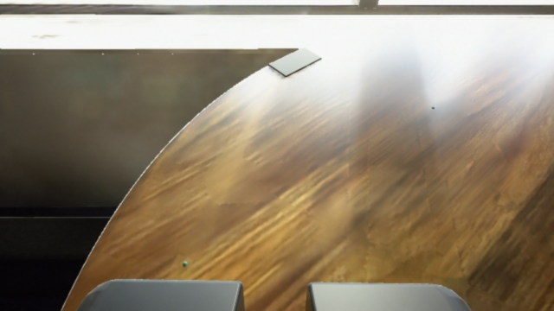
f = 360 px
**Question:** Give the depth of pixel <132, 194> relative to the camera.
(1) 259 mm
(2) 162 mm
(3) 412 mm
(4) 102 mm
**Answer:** 1

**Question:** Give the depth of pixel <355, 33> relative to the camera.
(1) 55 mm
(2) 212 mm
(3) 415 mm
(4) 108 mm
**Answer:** 3

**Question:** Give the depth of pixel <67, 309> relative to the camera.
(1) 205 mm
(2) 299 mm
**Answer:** 1

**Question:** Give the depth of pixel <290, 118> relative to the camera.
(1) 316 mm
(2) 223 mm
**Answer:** 1

